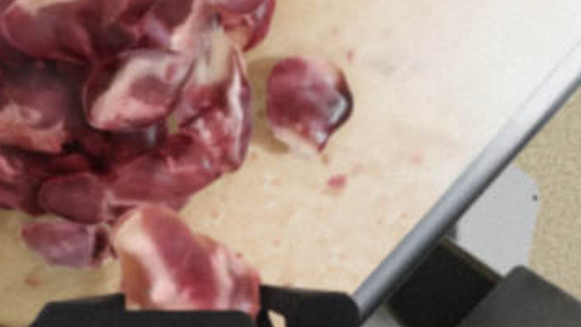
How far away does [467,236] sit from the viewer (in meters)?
0.86

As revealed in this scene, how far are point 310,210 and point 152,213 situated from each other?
14.4cm

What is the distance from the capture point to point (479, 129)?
30.7 cm

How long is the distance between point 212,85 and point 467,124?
0.17m

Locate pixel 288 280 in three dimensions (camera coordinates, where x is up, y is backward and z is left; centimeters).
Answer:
(-8.4, -30.2, 0.6)

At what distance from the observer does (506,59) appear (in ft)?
0.98

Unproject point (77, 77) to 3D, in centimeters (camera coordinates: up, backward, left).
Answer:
(4.7, -20.5, 11.6)

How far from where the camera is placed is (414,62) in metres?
0.28

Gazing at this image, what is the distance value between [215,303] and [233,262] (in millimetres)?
20

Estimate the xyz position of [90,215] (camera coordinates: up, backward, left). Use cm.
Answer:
(-3.0, -21.8, 11.7)

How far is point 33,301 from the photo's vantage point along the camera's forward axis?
0.25 metres

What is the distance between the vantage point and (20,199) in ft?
0.71

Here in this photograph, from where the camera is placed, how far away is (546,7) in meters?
0.30

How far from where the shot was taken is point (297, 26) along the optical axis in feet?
0.84

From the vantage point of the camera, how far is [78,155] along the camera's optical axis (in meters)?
0.21

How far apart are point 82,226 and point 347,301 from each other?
169 millimetres

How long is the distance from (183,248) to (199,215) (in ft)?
0.35

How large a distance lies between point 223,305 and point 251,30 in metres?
0.15
